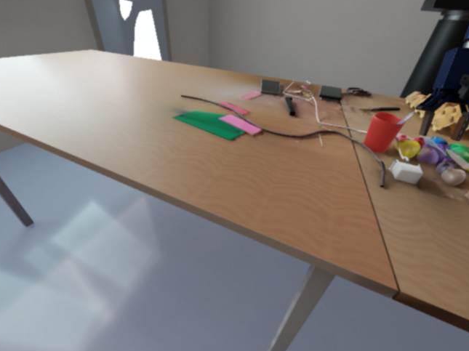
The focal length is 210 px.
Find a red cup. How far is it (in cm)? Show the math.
Position in the image: (376, 135)
Endpoints: (369, 147), (392, 114)
Span in the image = √((392 - 369)² + (147 - 114)²) = 40 px
True span ≈ 8.6 cm
Distance from the camera = focal length × true span / span in the image = 210 × 8.6 / 40 = 45.1 cm
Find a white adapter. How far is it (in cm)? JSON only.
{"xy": [399, 171], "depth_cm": 37.3}
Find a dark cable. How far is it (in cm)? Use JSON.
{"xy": [382, 166], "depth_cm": 39.1}
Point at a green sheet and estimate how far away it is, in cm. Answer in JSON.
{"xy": [200, 118], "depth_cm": 52.1}
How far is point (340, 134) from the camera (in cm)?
51.2
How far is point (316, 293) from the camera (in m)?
0.35
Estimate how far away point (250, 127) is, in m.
0.50
